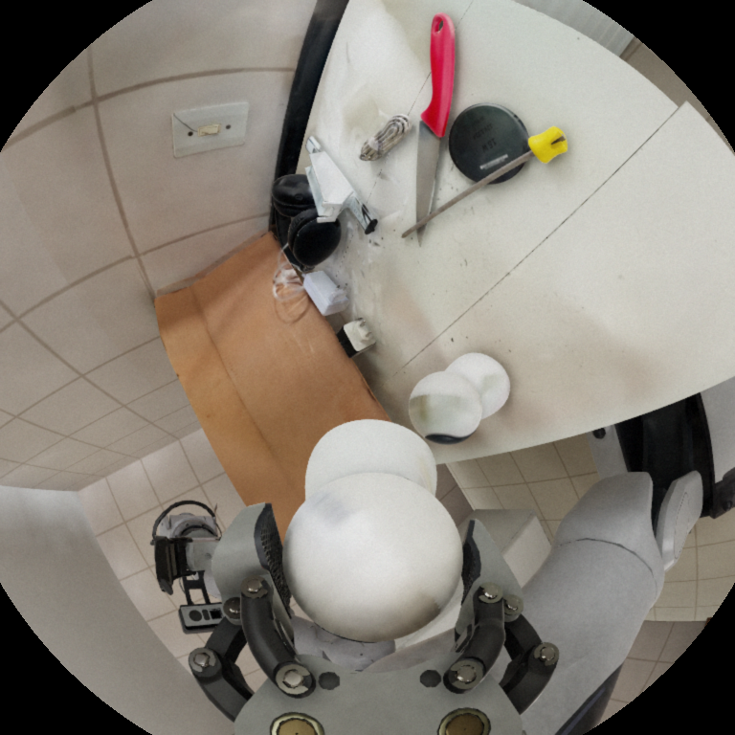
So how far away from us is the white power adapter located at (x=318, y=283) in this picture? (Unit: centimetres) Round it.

Roughly 51 cm.

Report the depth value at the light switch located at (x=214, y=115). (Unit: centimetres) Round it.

Roughly 29 cm.

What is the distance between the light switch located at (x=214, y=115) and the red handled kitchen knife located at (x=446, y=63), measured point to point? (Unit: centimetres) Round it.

Roughly 35 cm.

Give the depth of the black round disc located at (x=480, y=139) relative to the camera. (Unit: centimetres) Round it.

Roughly 20 cm.

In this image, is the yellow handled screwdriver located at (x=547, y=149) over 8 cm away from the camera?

Yep.

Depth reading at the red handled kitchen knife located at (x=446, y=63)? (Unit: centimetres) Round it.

Roughly 17 cm.

